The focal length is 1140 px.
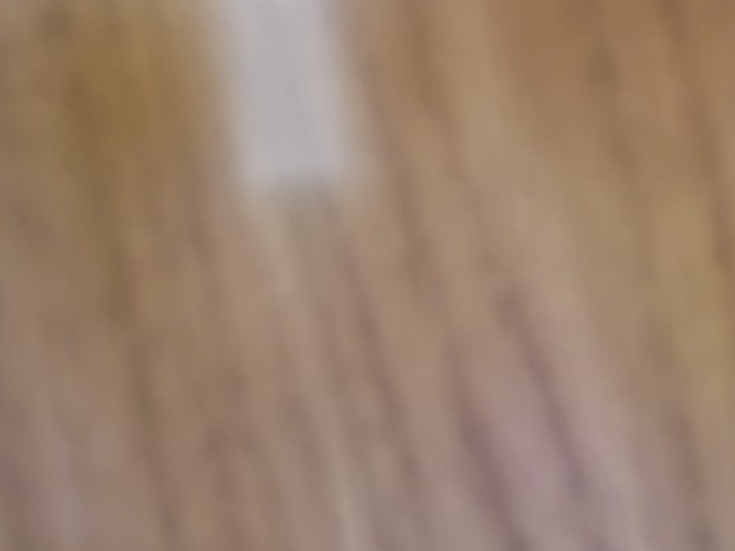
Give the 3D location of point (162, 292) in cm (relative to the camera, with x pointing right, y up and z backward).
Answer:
(-1.6, -0.1, -9.1)

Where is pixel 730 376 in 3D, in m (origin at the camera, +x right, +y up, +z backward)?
(0.028, -0.008, -0.088)

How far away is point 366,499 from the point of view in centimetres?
9.0

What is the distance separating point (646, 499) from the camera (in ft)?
0.29

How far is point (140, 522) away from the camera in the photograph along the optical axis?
0.301 feet

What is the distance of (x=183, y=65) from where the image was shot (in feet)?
0.30

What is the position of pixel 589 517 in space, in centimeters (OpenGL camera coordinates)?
(1.7, -1.9, -8.9)

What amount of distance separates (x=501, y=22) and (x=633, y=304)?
0.96 inches

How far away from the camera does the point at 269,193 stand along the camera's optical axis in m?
0.09

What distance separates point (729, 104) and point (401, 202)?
27 millimetres

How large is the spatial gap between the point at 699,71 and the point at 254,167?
0.04m

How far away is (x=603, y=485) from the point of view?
0.09m

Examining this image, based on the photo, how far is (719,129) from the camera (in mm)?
87

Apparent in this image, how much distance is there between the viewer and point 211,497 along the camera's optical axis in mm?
91

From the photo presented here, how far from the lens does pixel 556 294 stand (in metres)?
0.09
